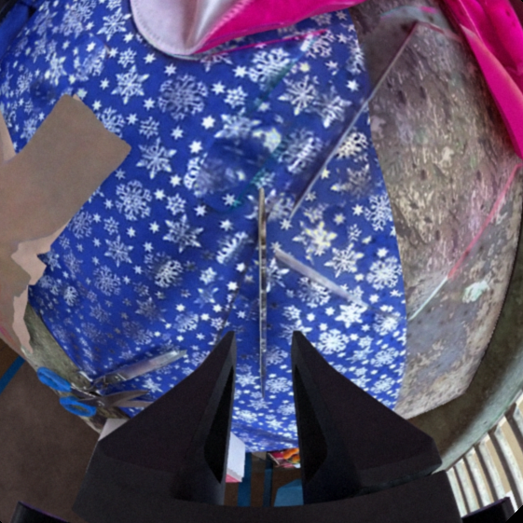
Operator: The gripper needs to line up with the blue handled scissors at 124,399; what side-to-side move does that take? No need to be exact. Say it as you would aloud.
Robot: Left by fourteen centimetres
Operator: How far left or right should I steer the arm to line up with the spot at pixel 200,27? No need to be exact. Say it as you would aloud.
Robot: Left by three centimetres
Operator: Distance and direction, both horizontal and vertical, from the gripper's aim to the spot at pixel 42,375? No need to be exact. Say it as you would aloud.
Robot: Left by twenty-nine centimetres, then down by seventeen centimetres
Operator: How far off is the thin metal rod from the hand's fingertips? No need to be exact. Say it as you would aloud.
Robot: Six centimetres
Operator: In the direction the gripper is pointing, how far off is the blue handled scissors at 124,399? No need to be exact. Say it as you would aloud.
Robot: Four centimetres
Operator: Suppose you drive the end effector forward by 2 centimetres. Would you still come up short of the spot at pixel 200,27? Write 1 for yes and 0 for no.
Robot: 1
